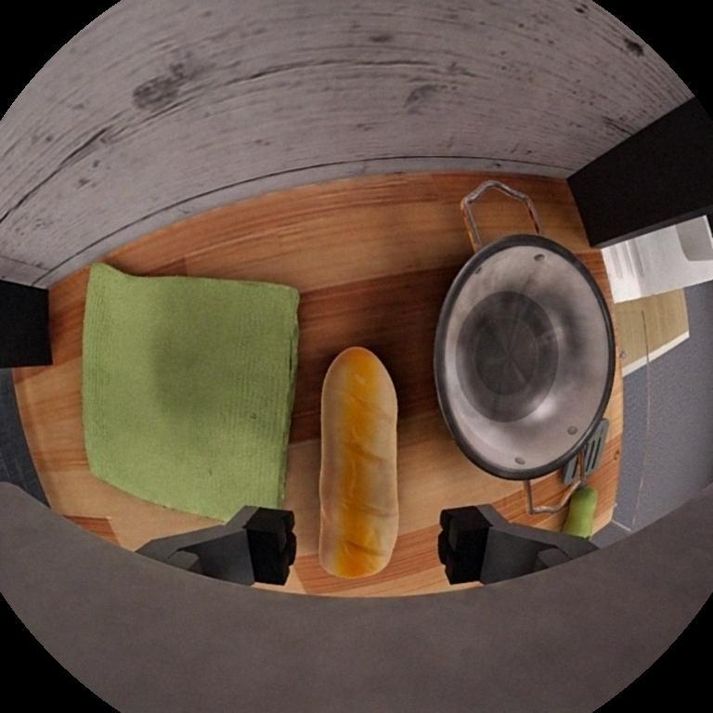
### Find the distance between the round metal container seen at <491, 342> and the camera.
12.5 cm

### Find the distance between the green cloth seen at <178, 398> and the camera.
10.7 cm

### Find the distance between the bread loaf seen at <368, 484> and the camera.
9.4 cm

